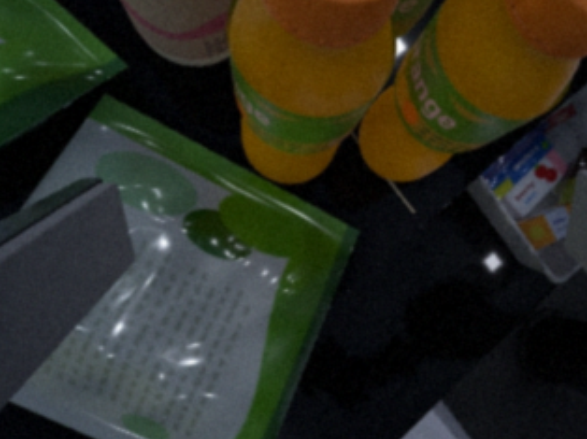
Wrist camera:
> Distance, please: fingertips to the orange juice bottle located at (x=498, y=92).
Approx. 2.6 inches
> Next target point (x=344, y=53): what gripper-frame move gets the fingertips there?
Left 0.0 inches, up 1.2 inches and forward 1.2 inches
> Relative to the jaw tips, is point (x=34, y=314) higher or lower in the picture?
Lower
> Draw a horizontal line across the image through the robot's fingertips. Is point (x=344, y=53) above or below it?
Above
